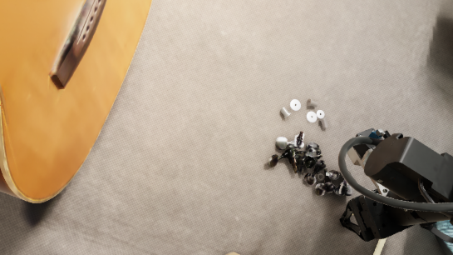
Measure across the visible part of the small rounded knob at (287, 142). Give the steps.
Actual size ~ 4.1 cm
Endpoints: (276, 146), (302, 139)
Apparent size = sqrt((302 - 276)**2 + (146 - 139)**2) = 27 px
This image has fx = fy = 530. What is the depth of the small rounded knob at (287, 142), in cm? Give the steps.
Distance = focal length * actual size / apparent size = 530 * 4.1 / 27 = 80.5 cm
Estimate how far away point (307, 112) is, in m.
0.838
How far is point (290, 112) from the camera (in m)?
0.822
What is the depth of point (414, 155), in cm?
60.8
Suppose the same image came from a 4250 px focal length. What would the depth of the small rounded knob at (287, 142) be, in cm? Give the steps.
Distance = focal length * actual size / apparent size = 4250 * 4.1 / 27 = 645.4 cm
